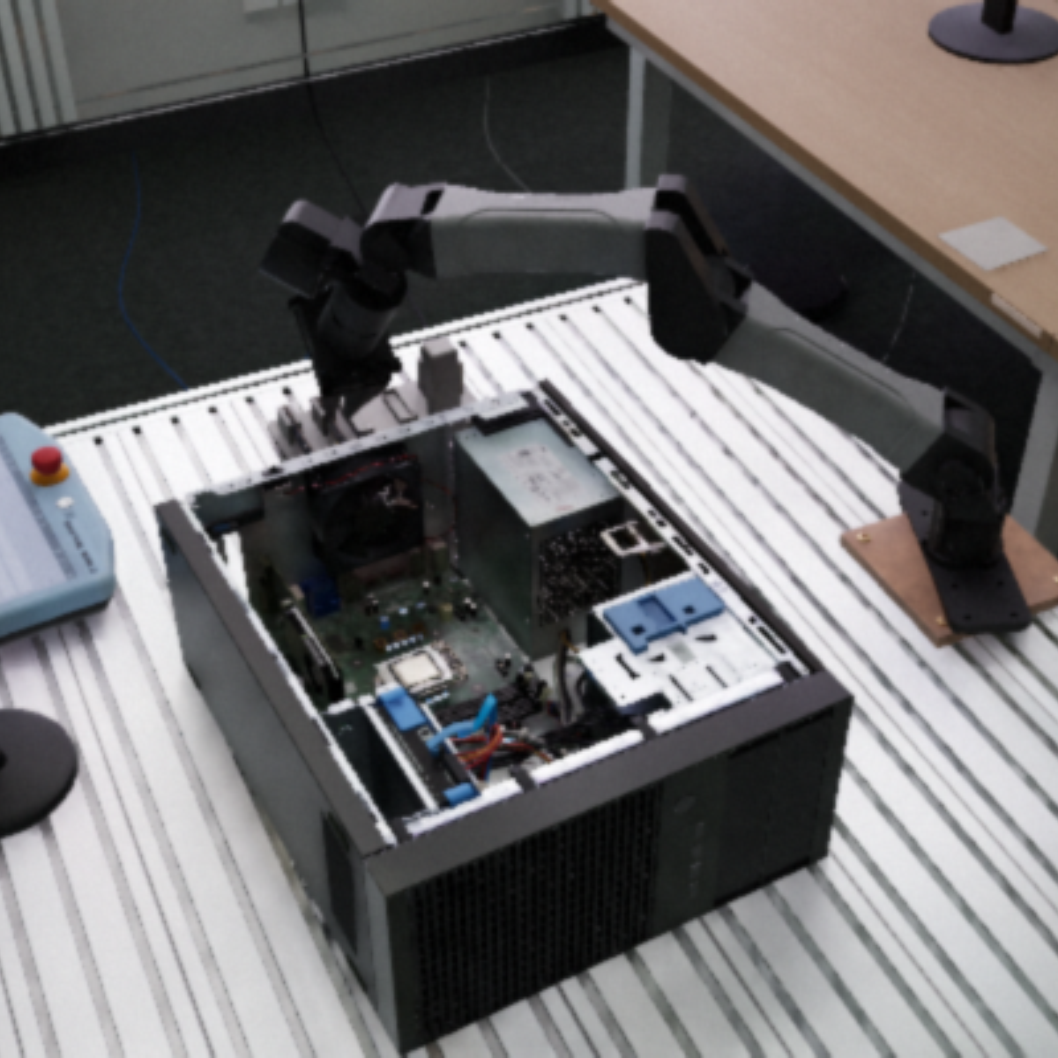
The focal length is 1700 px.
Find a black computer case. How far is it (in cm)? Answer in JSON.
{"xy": [662, 771], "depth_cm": 112.5}
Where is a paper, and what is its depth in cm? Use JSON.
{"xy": [974, 242], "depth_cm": 205.7}
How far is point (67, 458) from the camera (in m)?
1.617
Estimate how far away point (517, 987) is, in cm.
118.6
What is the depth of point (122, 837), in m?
1.318
